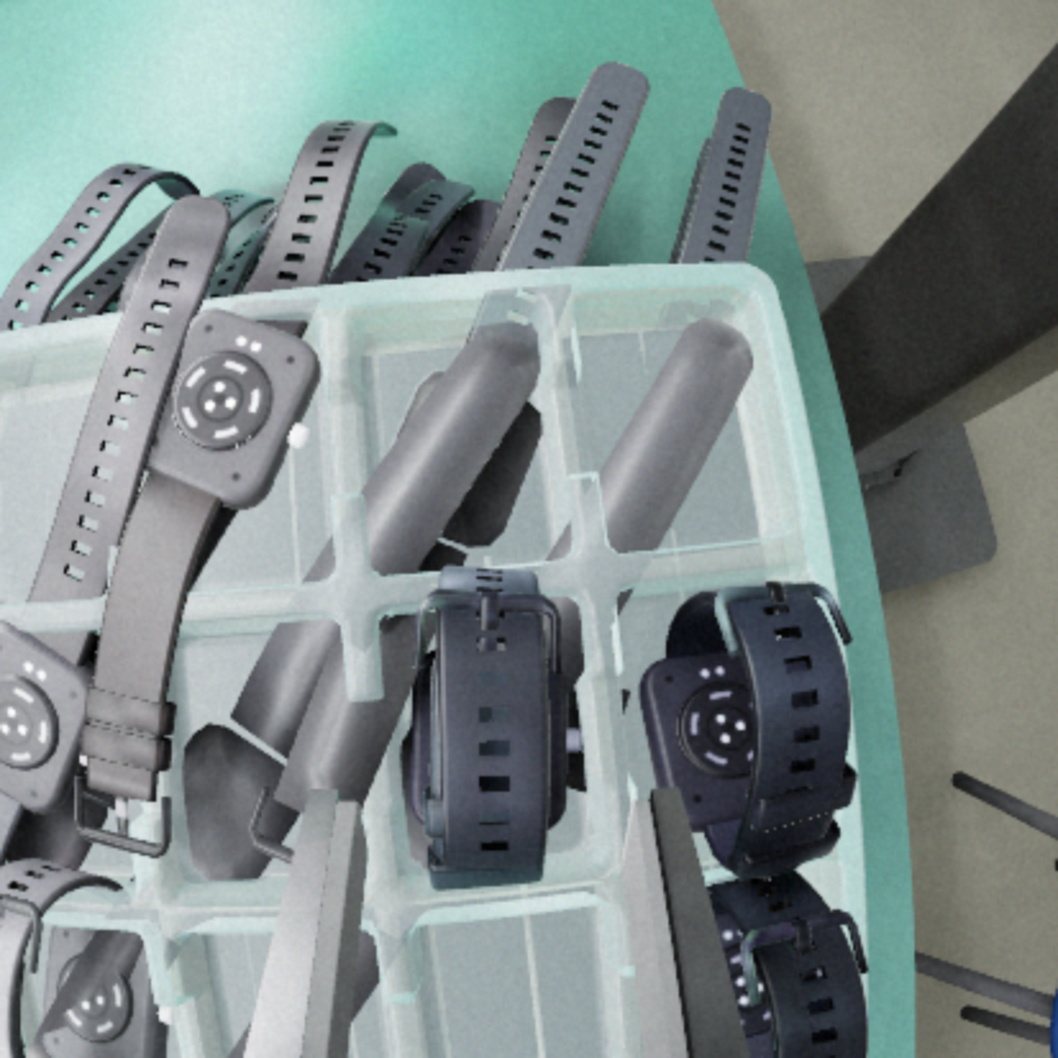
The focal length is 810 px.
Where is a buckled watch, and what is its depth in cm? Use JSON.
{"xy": [508, 733], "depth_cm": 14.1}
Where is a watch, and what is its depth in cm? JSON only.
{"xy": [198, 239], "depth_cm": 19.5}
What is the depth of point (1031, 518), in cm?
105.3
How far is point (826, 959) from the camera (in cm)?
13.5
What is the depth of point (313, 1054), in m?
0.076
